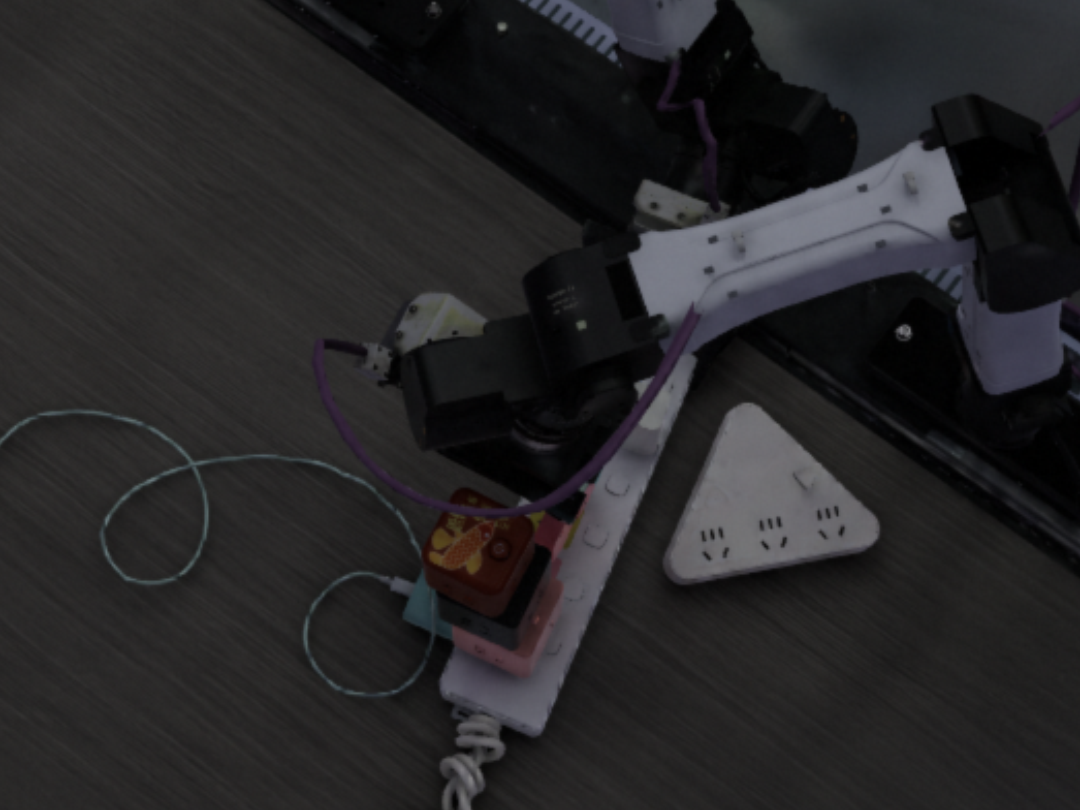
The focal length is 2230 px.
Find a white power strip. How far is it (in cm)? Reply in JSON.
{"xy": [779, 499], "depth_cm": 156.9}
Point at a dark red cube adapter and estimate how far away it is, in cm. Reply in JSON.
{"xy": [482, 575], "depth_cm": 138.2}
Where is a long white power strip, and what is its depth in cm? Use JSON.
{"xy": [608, 527], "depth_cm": 157.4}
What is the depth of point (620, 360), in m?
1.216
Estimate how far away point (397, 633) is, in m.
1.583
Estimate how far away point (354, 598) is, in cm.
159.3
